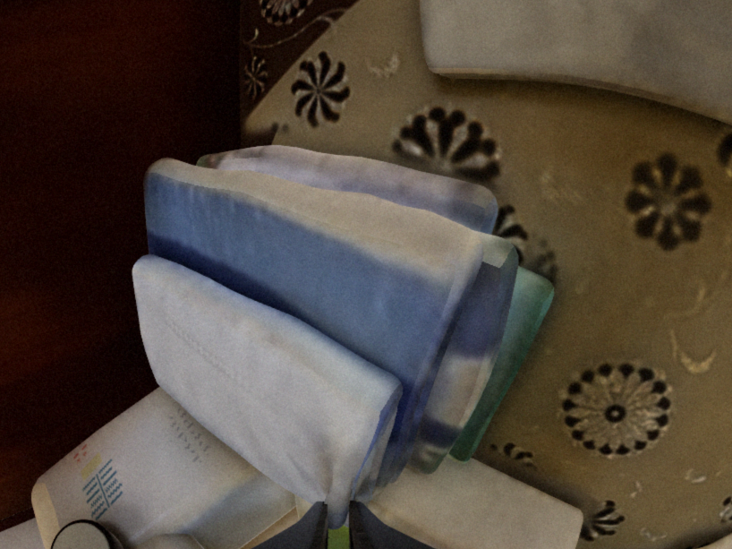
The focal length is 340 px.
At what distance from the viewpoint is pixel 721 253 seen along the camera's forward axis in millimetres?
97

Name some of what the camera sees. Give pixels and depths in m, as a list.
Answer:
- blue striped towel [318, 261]: 0.140 m
- white towel [219, 346]: 0.167 m

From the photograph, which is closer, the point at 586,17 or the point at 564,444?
the point at 586,17

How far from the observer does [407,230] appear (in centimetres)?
11.5

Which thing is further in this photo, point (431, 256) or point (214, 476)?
point (214, 476)

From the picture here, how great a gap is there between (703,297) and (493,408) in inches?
5.15

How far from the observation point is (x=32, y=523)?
189 millimetres

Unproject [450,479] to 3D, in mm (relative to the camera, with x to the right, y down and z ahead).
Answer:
(58, 133, 194)

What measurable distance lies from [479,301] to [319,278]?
0.215 feet

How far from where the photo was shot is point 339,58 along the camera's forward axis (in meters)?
0.195

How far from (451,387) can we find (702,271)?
0.445ft

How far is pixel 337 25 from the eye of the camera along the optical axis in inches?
7.33

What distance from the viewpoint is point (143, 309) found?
21.1 centimetres

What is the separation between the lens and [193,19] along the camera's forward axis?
0.232 m

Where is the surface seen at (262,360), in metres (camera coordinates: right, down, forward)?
(-0.047, 0.040, 0.150)

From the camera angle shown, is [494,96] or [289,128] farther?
[289,128]

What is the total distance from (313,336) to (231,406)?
0.084 m

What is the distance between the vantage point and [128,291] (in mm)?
273
